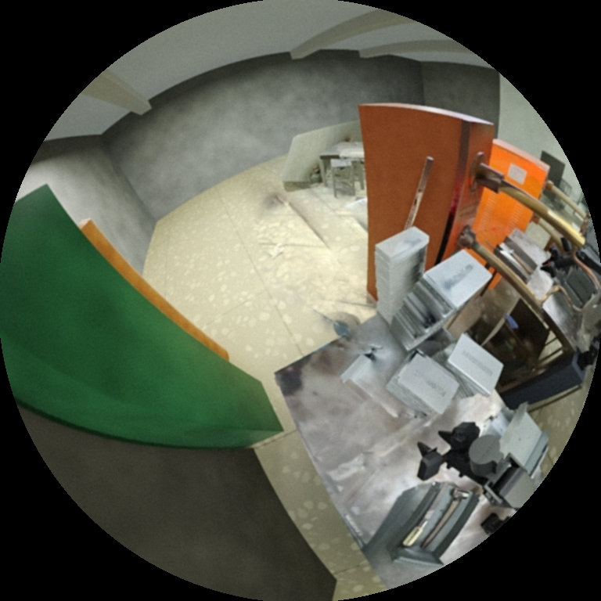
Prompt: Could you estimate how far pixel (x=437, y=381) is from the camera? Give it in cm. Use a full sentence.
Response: The range from the camera to pixel (x=437, y=381) is 46.7 cm.

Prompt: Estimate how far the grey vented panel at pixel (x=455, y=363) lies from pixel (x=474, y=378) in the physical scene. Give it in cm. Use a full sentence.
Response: As the crow flies, pixel (x=474, y=378) to the grey vented panel at pixel (x=455, y=363) is 7.3 cm.

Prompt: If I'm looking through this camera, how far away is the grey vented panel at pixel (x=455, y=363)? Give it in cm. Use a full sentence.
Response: The distance between the lens and the grey vented panel at pixel (x=455, y=363) is 42.6 cm.

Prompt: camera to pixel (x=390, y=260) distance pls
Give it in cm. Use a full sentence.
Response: Pixel (x=390, y=260) appears at a camera distance of 51.2 cm.

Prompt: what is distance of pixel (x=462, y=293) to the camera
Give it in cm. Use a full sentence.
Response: The range from the camera to pixel (x=462, y=293) is 34.9 cm.

